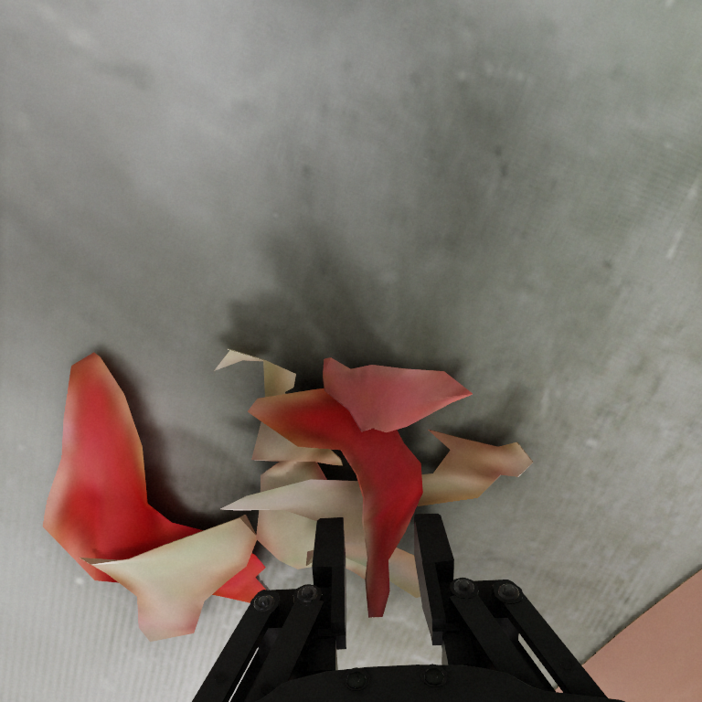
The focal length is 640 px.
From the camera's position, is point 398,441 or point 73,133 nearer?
point 73,133

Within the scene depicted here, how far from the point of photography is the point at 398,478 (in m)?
0.18

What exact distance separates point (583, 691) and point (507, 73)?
13.7cm

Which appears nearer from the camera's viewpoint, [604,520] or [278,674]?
[278,674]

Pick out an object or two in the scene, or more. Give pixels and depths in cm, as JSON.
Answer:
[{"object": "red curved scrap", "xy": [387, 488], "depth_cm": 18.0}]

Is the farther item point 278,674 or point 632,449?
point 632,449

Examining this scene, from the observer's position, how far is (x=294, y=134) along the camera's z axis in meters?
0.16

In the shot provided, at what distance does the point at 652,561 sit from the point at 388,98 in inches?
6.77

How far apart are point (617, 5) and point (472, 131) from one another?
43 millimetres

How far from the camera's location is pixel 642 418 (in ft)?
0.64

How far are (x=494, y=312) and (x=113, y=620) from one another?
6.49 inches

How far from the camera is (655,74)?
0.512 ft

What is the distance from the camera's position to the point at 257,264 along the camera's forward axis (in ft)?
0.56

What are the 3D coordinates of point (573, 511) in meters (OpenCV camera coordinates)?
(0.072, 0.052, 0.206)

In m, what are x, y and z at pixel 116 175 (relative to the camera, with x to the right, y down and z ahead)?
(-0.060, -0.044, 0.162)

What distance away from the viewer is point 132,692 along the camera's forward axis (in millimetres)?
233

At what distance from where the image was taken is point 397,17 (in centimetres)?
15.0

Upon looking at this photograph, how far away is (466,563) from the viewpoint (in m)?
0.21
